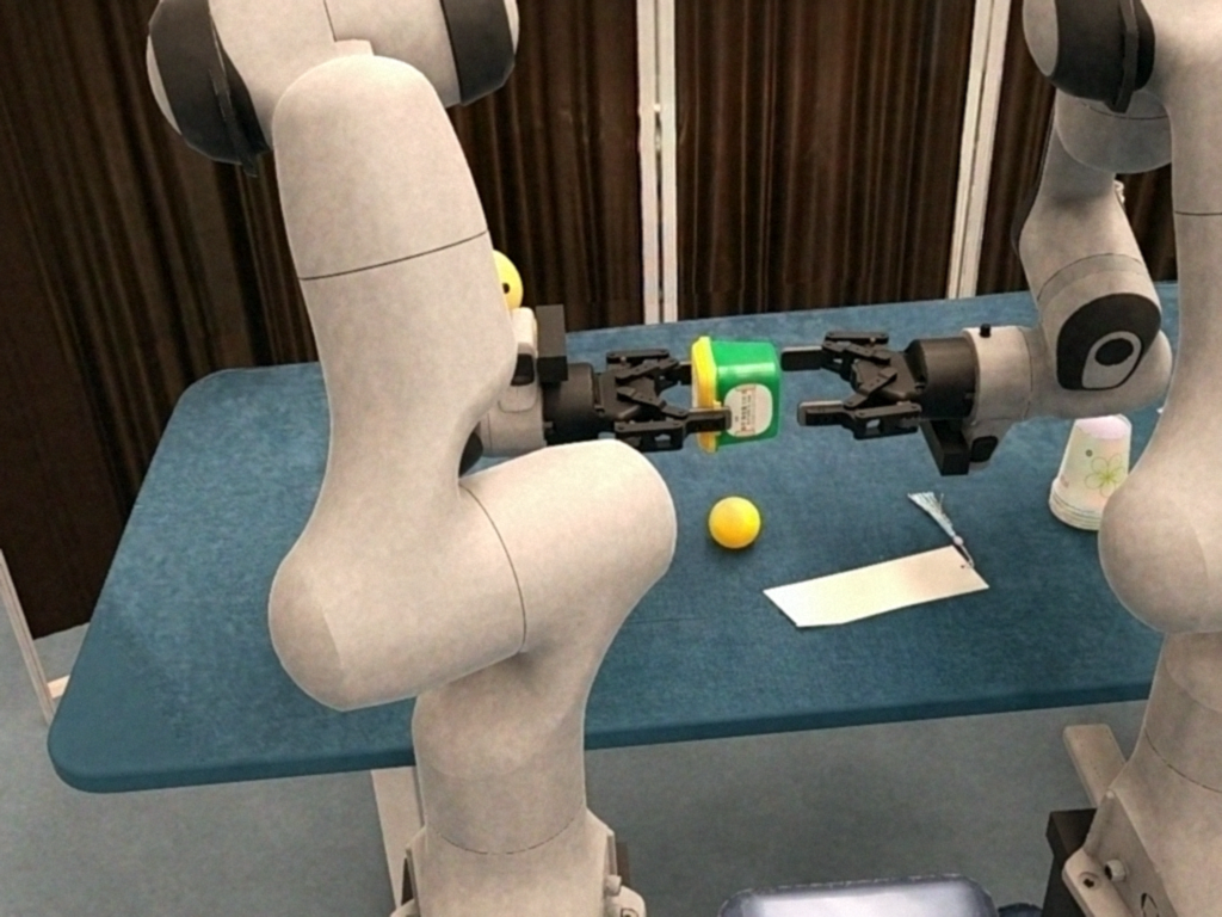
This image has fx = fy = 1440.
Q: Judging from the image, how far is the yellow ball located at <730, 531> from the green lidded container located at <744, 365>, in m? Tell me briefly.
A: About 0.21 meters.
Q: How wide do my fingers need to spread to hold the yellow ball, in m? Tell me briefly.
A: 0.05 meters or so.
